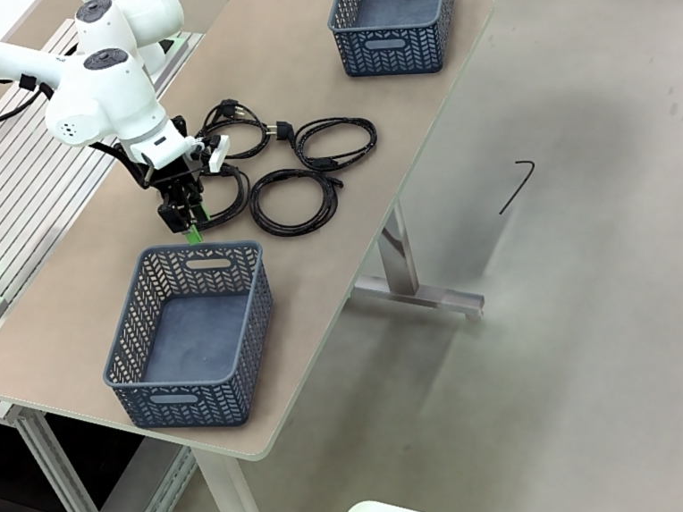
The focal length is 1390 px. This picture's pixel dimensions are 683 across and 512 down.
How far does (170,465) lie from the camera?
320.1 centimetres

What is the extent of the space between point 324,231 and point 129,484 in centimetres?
98.1

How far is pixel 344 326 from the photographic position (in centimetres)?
356.3

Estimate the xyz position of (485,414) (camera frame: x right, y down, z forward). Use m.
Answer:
(0.342, 0.375, 3.284)

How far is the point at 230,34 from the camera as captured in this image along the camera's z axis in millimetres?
2993

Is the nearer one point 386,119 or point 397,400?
point 386,119

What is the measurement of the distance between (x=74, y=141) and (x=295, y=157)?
0.583 meters

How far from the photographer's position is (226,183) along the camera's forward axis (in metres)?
2.659

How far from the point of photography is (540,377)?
10.915 ft

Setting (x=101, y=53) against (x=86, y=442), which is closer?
(x=101, y=53)

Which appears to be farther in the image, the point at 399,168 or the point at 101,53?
the point at 399,168

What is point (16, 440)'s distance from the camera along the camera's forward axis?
321.1cm

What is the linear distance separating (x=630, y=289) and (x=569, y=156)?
521 mm

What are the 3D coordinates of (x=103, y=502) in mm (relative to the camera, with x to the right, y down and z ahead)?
(-539, 559, 3141)

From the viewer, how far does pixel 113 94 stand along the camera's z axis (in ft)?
7.037

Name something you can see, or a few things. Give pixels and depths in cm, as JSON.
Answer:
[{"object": "black power cable", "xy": [281, 133], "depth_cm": 268.4}, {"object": "blue-grey plastic basket", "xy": [196, 348], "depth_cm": 237.7}, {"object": "black coiled cable", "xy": [283, 174], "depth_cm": 263.1}]

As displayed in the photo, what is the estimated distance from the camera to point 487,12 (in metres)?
2.866

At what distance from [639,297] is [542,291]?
0.797ft
